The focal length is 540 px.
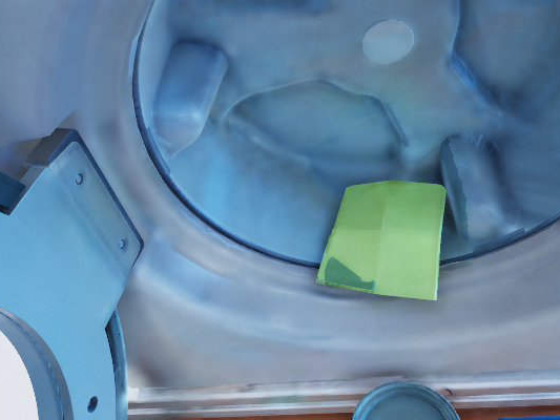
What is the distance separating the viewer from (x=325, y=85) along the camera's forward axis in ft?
1.086

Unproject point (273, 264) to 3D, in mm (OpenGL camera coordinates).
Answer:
(-4, -32, -318)

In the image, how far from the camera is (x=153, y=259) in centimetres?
28.1

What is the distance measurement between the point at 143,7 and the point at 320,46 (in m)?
0.123

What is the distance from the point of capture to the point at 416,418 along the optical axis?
1.052ft

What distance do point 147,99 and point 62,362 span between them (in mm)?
119

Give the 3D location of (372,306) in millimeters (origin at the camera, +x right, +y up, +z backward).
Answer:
(56, -58, -329)

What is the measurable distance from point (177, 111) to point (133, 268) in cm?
8.0

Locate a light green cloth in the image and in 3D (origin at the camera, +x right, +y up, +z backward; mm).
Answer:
(374, 215), at (56, -3, -320)

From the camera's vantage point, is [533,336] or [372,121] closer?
[533,336]

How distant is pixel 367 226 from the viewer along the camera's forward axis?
0.320 m

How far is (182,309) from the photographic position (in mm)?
293

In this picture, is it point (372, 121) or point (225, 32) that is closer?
point (225, 32)

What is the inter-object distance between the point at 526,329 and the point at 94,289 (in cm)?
22.7

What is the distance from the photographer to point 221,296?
12.08 inches

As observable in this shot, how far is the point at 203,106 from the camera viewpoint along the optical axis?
271 millimetres

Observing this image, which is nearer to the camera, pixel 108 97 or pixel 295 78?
pixel 108 97

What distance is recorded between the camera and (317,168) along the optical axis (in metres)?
0.371
